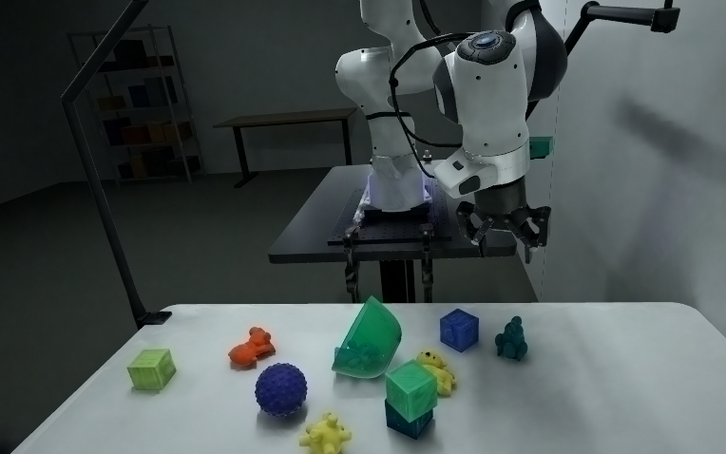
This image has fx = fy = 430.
**Question:** Can you estimate how far the blue cube seen at [459, 337] is from the orange toy seen at [254, 347]? I need it in cm. Reply in plain English.
**Answer:** Somewhere around 39.9 cm.

**Question:** How far is it from the yellow spiky toy seen at [321, 444] over to the teal toy seen at [513, 331]? I need it in cm. Reply in plain English.
**Answer:** The distance is about 39.3 cm.

**Question:** How far is the purple ball seen at [285, 395] away from the green bowl seen at [379, 331]? I need it in cm. Reply in plain English.
**Answer:** Straight line: 17.9 cm.

**Question:** The purple ball seen at [285, 395]: less than 30 cm from camera? Reply YES or NO.
**Answer:** NO.

**Question:** Depth to the yellow spiky toy seen at [321, 444], please. I need it in cm. Reply in plain English.
**Answer:** 58.1 cm, roughly.

**Question:** Could you tell me how far apart the spot at [80, 432] and the light green cube seen at [156, 369] really are? I need it in cm. Reply in plain English.
**Answer:** I'd say 14.4 cm.

**Question:** Estimate the distance that separates the spot at [557, 255] and the spot at [472, 415]. I need it in cm. Reply in plain English.
**Answer:** About 143.8 cm, straight-line.

